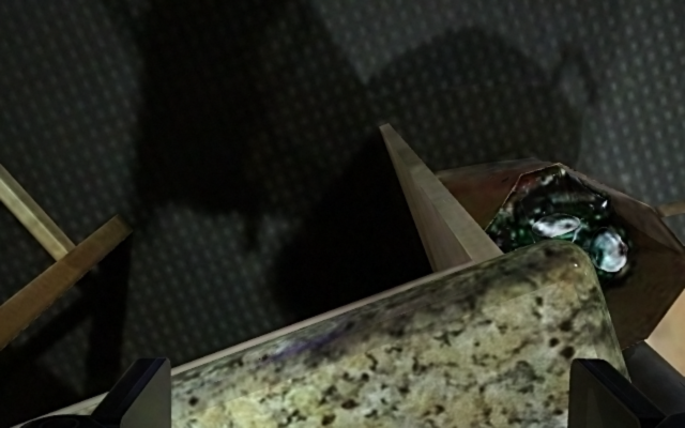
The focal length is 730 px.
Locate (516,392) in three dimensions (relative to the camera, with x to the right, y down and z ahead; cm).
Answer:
(8.5, 8.7, 35.8)

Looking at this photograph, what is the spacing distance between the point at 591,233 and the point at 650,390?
245 mm

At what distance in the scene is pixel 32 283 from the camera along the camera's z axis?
3.061 feet

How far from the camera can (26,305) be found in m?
0.89

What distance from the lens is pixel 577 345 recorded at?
35.3cm

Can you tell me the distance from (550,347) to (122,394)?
263 millimetres

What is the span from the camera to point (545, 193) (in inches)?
44.30

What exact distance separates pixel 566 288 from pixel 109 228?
1.03 metres

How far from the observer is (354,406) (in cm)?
35.8

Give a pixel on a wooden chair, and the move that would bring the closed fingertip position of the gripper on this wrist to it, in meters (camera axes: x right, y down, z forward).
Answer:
(46, 233), offset (-0.442, -0.010, 0.908)

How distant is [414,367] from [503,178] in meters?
0.85

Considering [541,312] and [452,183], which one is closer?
[541,312]

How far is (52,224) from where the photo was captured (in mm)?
1105

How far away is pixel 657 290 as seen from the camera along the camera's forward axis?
3.475ft

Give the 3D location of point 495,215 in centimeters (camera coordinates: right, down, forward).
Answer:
(21.5, 0.2, 103.5)

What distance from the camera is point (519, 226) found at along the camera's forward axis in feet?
3.68

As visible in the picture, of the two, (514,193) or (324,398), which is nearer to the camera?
(324,398)

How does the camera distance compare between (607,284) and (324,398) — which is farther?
(607,284)
